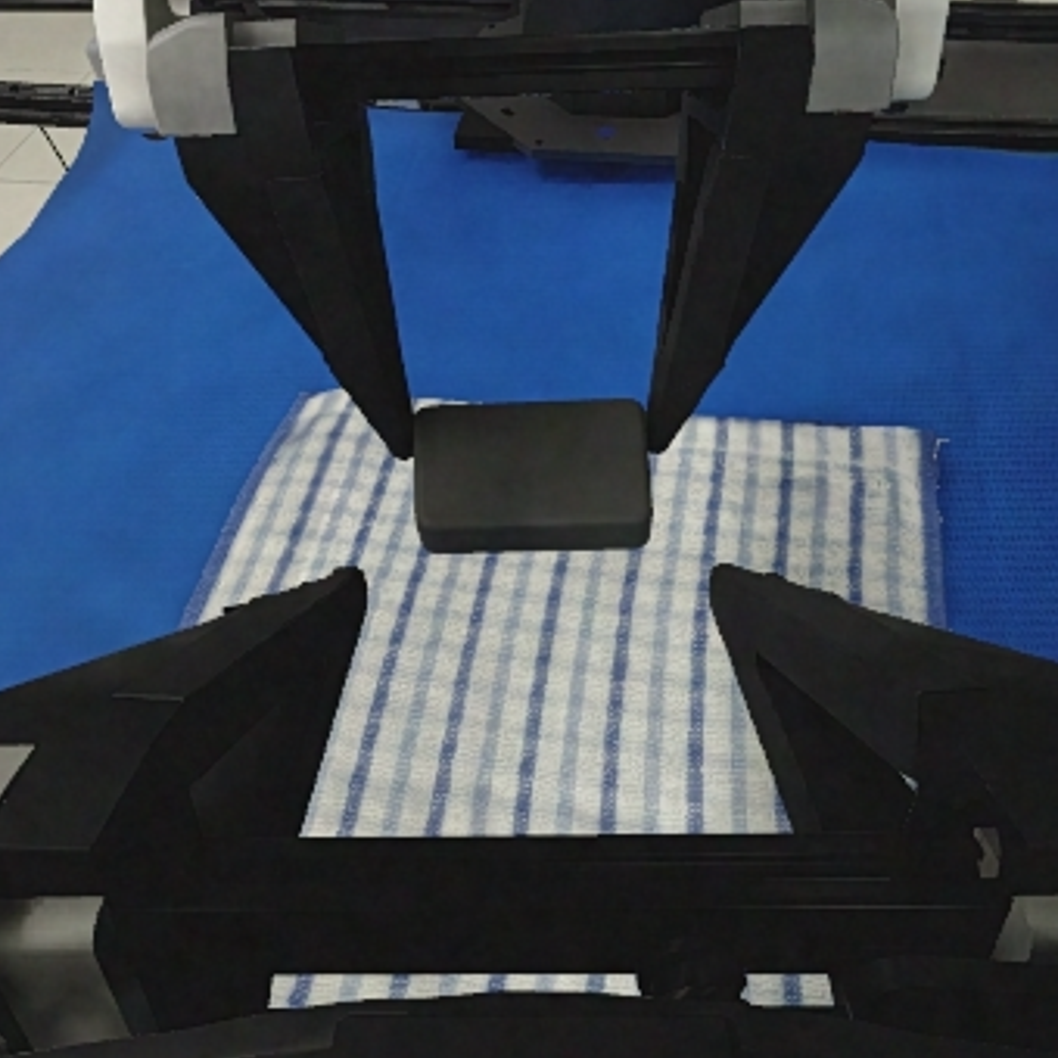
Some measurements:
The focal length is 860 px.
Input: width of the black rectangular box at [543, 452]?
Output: It measures about 2.1in.
